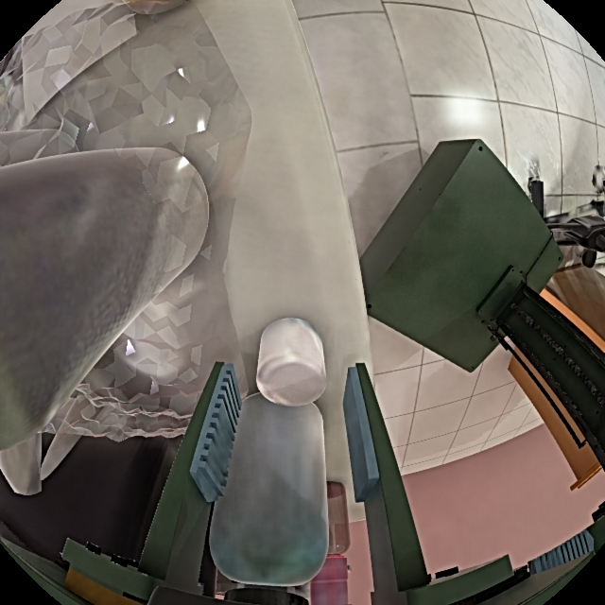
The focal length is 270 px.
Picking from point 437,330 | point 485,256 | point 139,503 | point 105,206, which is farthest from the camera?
point 437,330

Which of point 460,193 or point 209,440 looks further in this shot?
point 460,193

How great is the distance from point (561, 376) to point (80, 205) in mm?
720

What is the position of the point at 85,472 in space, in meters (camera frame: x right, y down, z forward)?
(-0.133, 0.104, 0.100)

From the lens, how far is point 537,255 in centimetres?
54.9

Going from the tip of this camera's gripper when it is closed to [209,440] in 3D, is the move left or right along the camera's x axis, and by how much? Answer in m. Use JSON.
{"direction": "left", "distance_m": 0.022}

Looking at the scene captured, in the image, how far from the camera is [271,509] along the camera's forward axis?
8.5 centimetres

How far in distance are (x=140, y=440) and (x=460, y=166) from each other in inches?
26.57

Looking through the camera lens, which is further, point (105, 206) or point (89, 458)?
point (89, 458)

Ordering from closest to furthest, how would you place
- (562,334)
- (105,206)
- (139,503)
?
(105,206), (139,503), (562,334)

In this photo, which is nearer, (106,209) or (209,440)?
(106,209)

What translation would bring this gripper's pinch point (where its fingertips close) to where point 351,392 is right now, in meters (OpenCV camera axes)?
(0.022, -0.002, -0.013)

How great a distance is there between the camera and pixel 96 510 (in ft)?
0.26

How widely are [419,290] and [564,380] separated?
16.80 inches

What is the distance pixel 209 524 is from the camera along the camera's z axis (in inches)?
6.38

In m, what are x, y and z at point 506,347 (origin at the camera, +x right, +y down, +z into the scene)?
(0.502, 0.111, 0.516)

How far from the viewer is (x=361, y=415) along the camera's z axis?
77 millimetres

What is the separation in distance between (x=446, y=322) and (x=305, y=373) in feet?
2.23

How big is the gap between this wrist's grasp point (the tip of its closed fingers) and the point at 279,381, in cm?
0.5

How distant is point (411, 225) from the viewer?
56.3 centimetres

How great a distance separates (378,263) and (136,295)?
0.63m

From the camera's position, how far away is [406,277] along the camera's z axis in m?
0.59

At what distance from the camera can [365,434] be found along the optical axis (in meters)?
0.07

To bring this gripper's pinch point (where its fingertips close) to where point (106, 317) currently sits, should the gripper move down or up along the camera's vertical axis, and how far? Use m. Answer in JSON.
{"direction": "up", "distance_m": 0.031}

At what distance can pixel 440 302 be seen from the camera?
624 millimetres

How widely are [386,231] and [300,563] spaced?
0.72 metres

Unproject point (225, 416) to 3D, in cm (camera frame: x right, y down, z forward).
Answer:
(-2.7, 3.9, 8.3)
